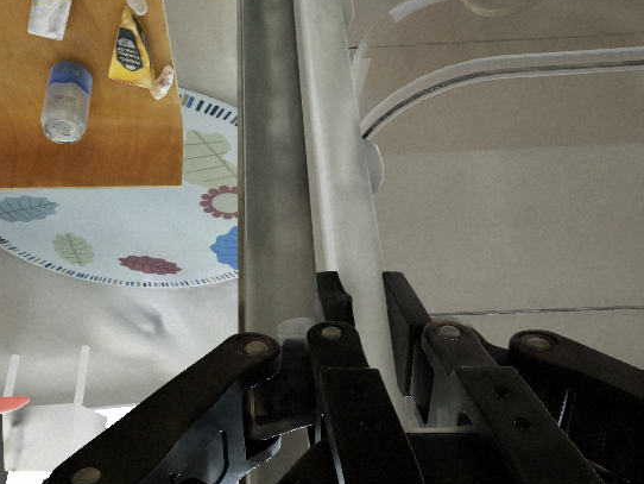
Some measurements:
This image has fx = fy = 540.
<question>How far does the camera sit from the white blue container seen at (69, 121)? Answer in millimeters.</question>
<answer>Roughly 801 millimeters from the viewpoint.</answer>
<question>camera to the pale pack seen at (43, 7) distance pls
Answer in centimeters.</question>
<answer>Roughly 70.9 centimeters from the viewpoint.</answer>
